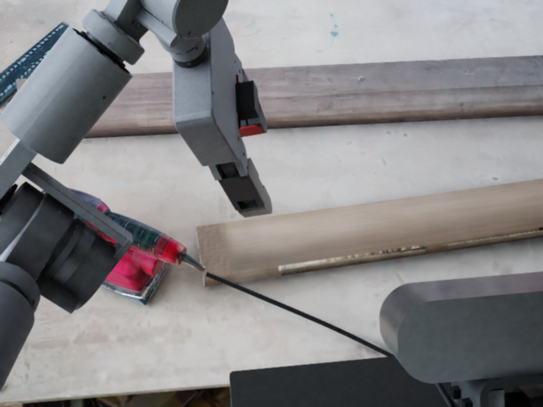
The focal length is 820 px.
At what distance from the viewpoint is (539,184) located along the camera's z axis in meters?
1.34

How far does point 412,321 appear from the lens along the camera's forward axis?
40.4cm

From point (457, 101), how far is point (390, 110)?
0.12 meters

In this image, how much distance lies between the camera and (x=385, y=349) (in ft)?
3.95

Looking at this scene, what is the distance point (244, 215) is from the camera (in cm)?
112.9

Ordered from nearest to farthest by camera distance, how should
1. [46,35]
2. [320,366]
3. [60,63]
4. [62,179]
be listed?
[320,366]
[60,63]
[62,179]
[46,35]

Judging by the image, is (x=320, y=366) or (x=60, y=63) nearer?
(x=320, y=366)

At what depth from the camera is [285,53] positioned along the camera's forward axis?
4.977 feet

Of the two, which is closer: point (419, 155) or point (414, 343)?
point (414, 343)

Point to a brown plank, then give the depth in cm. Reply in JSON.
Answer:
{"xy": [302, 249], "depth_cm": 126.2}

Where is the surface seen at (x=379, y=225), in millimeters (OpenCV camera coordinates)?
(169, 34, 1289)

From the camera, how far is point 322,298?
1.25 metres

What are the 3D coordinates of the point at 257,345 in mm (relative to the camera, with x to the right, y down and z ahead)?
(-20, 208, 1203)

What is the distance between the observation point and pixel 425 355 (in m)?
0.41

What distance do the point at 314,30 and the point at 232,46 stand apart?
0.56 meters

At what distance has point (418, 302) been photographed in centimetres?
40.8

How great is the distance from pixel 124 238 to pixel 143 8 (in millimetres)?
217

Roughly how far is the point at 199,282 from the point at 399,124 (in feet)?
1.49
